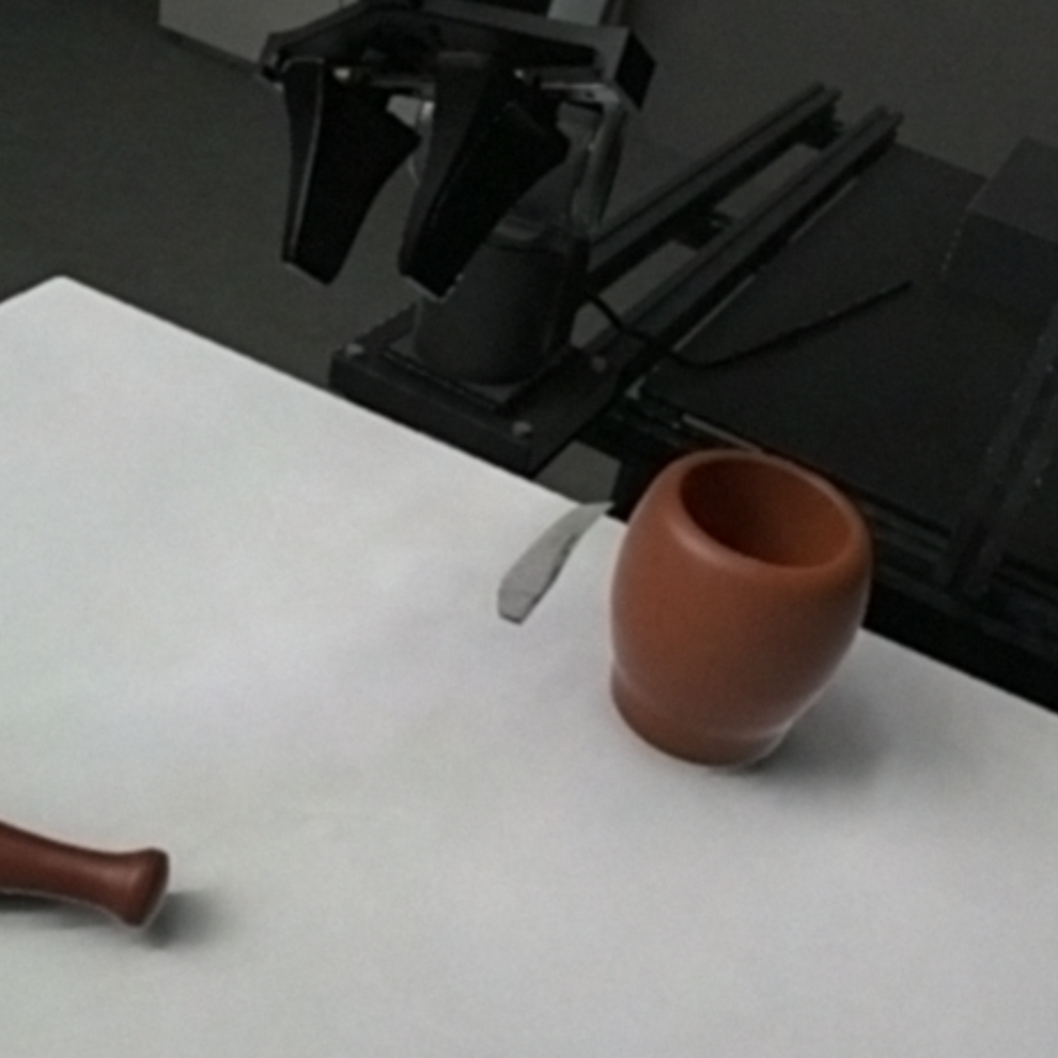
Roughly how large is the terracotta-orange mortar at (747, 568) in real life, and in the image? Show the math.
Actual size ≈ 13.0 cm
Opposite edges: (657, 749), (798, 468)
Apparent size = √((798 − 657)² + (749 − 468)²) = 314 px
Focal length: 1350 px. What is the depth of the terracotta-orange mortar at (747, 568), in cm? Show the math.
Distance = focal length × actual size / apparent size = 1350 × 13.0 / 314 = 55.9 cm
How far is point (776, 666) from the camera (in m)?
0.52
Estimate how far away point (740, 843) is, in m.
0.53
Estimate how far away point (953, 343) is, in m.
1.04
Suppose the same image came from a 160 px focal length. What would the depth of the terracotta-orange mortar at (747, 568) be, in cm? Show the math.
Distance = focal length × actual size / apparent size = 160 × 13.0 / 314 = 6.6 cm
